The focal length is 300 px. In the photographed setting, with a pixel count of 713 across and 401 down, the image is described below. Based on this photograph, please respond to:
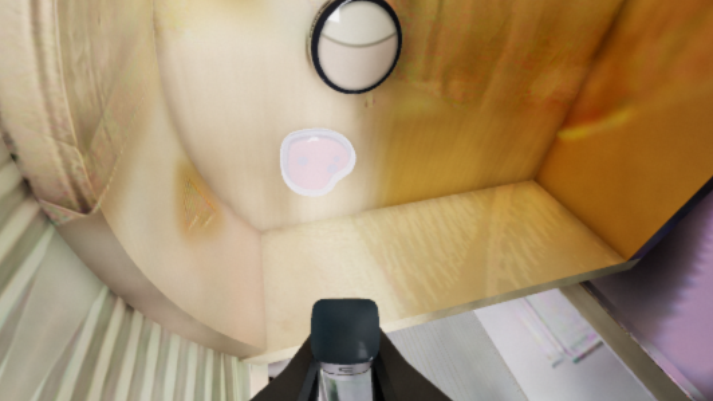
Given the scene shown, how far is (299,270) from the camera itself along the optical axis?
0.748ft

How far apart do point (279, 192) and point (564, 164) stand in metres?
0.248

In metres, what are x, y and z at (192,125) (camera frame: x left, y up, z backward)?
(0.102, 0.046, -0.183)

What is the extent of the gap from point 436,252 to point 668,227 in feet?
0.508

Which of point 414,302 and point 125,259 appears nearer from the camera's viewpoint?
point 125,259

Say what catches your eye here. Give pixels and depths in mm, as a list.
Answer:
- dark lipstick tube [345,353]: 89 mm
- pink heart-shaped container [322,164]: 212 mm
- round black-rimmed disc [341,51]: 164 mm

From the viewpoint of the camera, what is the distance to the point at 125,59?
0.365 ft

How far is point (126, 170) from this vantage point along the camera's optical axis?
113 millimetres

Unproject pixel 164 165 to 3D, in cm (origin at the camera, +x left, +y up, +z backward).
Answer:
(10.1, 1.8, -15.4)

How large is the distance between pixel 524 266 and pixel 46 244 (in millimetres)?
267

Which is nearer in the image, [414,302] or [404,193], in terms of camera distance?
[414,302]

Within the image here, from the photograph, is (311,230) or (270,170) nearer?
(270,170)

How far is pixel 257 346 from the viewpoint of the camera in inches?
7.08

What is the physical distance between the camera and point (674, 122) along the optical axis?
0.197m

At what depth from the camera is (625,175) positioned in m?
0.230

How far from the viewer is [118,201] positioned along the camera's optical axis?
0.346 ft

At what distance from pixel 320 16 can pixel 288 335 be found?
185 millimetres

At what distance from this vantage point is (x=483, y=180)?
11.52 inches
